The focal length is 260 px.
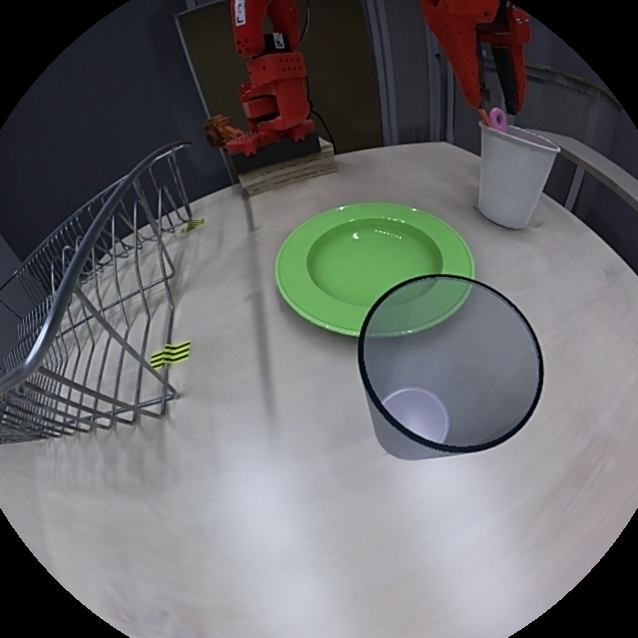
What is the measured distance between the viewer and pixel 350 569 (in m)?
0.068

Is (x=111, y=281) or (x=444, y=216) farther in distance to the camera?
(x=111, y=281)

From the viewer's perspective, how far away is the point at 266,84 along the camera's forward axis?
0.171 meters

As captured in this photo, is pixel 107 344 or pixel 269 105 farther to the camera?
pixel 269 105

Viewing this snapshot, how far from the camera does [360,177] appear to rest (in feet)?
0.862

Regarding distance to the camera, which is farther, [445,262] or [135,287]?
[135,287]

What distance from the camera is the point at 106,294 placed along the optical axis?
8.77 inches

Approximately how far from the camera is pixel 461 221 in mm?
187

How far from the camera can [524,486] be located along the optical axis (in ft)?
0.234

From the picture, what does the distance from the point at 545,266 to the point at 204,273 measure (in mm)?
281

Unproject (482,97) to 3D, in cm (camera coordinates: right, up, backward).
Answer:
(11.1, 15.1, -10.0)

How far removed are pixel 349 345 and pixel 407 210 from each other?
0.385 ft

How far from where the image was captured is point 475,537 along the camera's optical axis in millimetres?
65

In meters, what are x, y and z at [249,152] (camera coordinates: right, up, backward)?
(-0.074, 0.179, -0.227)

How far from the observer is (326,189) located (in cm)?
25.4

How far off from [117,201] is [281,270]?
0.103 m

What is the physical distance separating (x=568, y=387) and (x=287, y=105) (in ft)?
1.019
